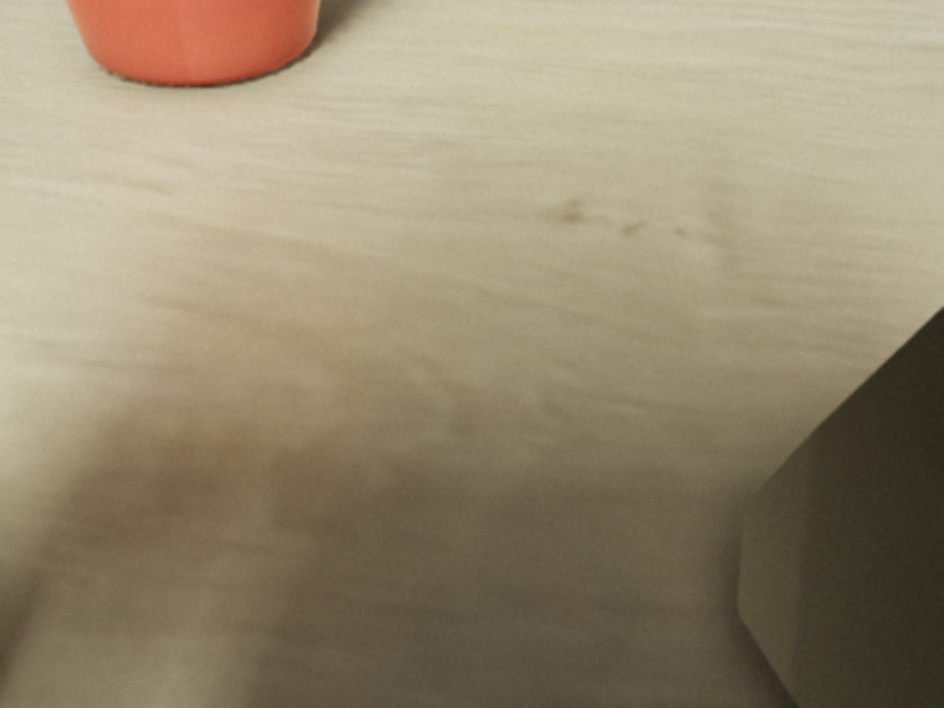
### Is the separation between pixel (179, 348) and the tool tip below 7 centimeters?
yes

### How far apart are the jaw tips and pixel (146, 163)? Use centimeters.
approximately 10.4 centimeters

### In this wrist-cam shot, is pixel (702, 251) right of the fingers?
yes

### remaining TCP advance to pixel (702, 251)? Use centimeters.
approximately 6.6 centimeters

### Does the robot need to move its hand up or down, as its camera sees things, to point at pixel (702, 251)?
up

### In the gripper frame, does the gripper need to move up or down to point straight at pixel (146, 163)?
up

